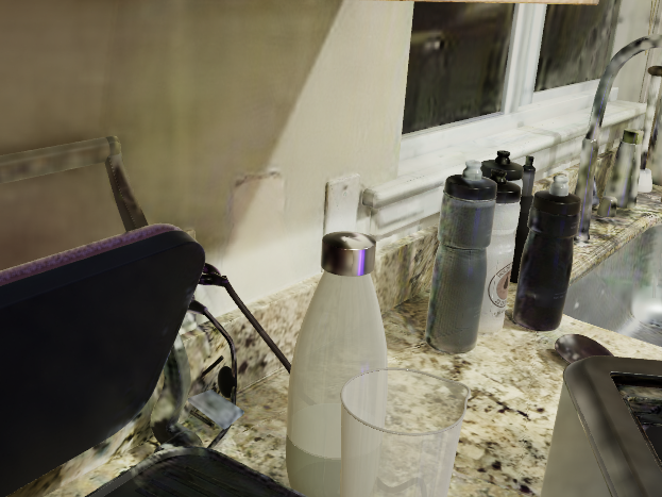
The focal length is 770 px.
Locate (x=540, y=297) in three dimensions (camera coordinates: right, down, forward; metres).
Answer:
(0.303, 0.071, 1.113)

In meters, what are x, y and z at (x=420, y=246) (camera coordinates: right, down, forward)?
(0.139, -0.003, 1.200)

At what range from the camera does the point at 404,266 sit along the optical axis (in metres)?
1.18

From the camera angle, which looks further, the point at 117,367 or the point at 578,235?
the point at 578,235

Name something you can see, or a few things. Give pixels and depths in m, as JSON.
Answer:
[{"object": "grey water bottle", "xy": [452, 313], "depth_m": 1.027}, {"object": "faucet", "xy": [587, 186], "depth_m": 1.517}, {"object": "slim whitish cylinder", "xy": [650, 108], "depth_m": 1.880}, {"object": "black bottle", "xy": [543, 299], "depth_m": 1.113}]

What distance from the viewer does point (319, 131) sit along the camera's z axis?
0.95 meters

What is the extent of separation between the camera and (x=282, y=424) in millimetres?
869

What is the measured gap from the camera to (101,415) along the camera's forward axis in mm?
635

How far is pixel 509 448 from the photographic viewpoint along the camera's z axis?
85.2 centimetres

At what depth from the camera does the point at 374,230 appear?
1097mm

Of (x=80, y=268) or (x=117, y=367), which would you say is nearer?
(x=80, y=268)

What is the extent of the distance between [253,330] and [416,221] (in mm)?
398

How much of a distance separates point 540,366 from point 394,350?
196mm

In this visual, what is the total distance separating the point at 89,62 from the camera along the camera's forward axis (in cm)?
66.9

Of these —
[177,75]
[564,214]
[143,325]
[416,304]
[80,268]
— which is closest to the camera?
[80,268]

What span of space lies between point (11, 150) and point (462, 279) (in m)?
0.59

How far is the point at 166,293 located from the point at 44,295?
0.13m

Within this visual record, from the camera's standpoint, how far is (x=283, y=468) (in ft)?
2.60
